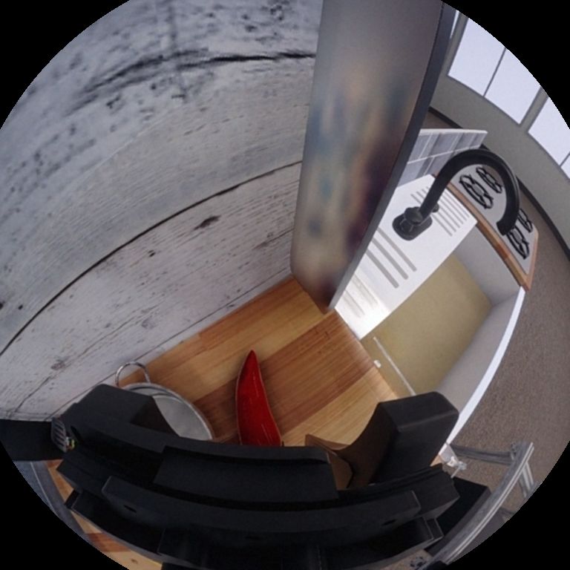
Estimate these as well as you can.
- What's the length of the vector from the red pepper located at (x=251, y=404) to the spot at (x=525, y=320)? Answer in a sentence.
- The distance of the red pepper located at (x=251, y=404) from the spot at (x=525, y=320) is about 160.7 centimeters.
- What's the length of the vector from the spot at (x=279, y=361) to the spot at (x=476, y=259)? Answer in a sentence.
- The distance of the spot at (x=279, y=361) from the spot at (x=476, y=259) is about 39.7 centimeters.
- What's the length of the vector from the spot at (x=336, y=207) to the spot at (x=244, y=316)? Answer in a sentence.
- The distance of the spot at (x=336, y=207) from the spot at (x=244, y=316) is about 12.1 centimeters.
